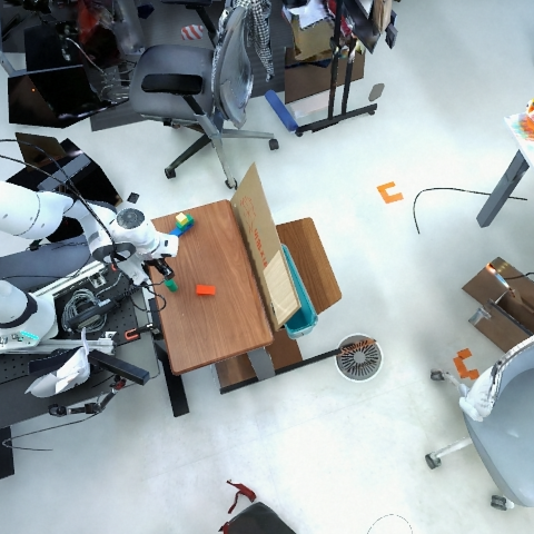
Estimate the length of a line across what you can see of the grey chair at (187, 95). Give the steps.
Physical span ~ 60.7 cm
Edges: (129, 95), (250, 95)
Span in pixels = 250 - 129 = 121 px
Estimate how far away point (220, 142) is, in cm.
267.9
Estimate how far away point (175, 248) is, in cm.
141.8
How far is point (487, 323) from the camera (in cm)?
233.7
